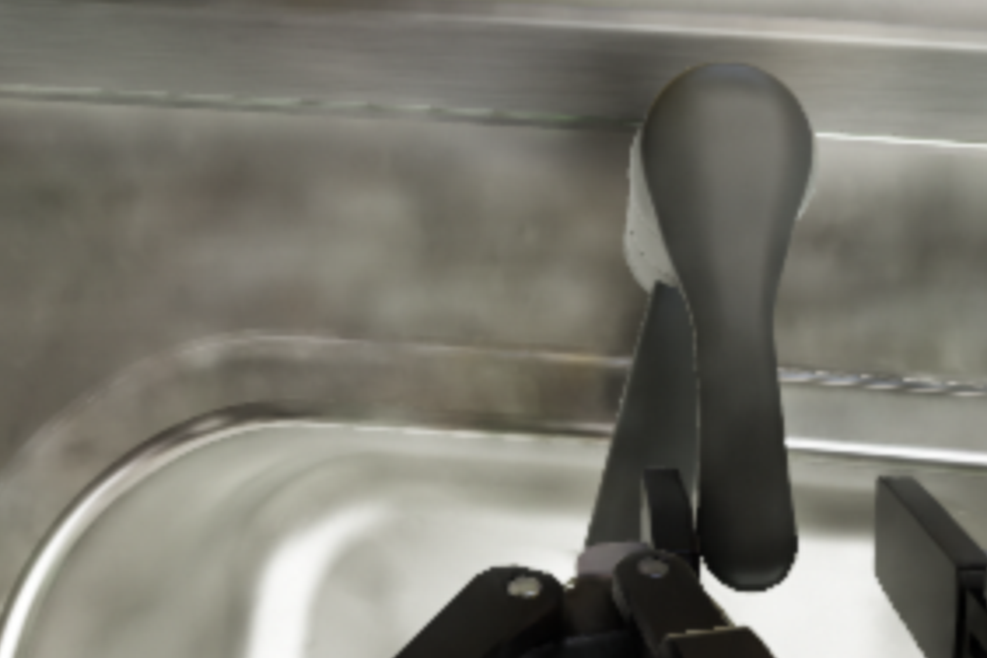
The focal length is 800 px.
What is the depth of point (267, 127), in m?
0.292
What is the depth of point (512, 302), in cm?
27.5
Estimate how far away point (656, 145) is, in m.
0.177
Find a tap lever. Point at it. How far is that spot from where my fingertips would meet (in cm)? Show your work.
Where the fingertips would meet: pixel (772, 518), depth ≈ 16.1 cm
Tap lever: pixel (712, 201), depth ≈ 17.0 cm
Ahead = object depth - fingertip depth = 17.0 - 16.1 = 0.9 cm
Right of the fingertips ≈ -1.1 cm
Down from the fingertips ≈ -6.4 cm
Straight-line distance = √(ahead² + right² + down²) = √(0.9² + (-1.1)² + (-6.4)²) = 6.6 cm
